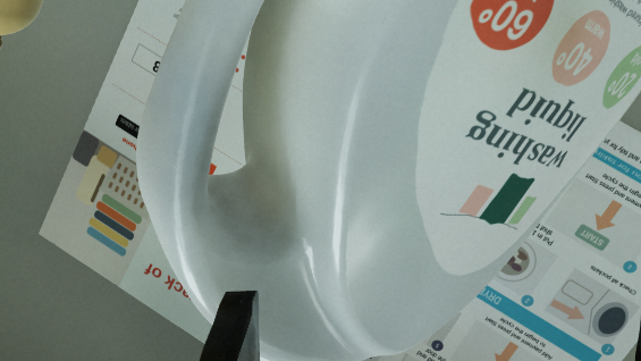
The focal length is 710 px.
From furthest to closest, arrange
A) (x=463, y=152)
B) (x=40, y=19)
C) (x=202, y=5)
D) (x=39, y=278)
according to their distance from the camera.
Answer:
1. (x=39, y=278)
2. (x=40, y=19)
3. (x=463, y=152)
4. (x=202, y=5)

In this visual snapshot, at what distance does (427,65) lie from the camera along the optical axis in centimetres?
22.0

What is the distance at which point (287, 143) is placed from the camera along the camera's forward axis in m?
0.254

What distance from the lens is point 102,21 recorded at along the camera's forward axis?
1054 millimetres

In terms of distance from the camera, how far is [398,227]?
0.249 meters

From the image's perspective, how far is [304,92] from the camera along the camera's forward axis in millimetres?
239

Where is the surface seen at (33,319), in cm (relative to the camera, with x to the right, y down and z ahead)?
(-48.3, 23.4, 120.0)

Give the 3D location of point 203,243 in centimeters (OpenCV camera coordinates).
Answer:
(-4.0, 2.1, 24.2)

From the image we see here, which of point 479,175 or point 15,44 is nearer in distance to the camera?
point 479,175

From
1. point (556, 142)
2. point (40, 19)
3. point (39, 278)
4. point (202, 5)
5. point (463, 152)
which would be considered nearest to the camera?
point (202, 5)

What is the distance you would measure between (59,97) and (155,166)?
934mm

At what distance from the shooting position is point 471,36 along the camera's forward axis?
218 millimetres

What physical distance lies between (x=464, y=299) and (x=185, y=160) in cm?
14.2

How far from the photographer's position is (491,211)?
26.8 cm

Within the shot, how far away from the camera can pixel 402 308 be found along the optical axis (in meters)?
0.280

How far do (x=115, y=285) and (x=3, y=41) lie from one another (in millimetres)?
417

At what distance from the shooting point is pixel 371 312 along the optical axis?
273 mm

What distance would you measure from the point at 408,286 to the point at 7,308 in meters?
1.109

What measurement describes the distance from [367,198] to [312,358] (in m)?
0.084

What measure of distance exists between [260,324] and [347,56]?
106 mm

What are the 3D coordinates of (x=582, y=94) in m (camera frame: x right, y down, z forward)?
(0.092, -0.030, 0.252)

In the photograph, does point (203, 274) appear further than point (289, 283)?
No
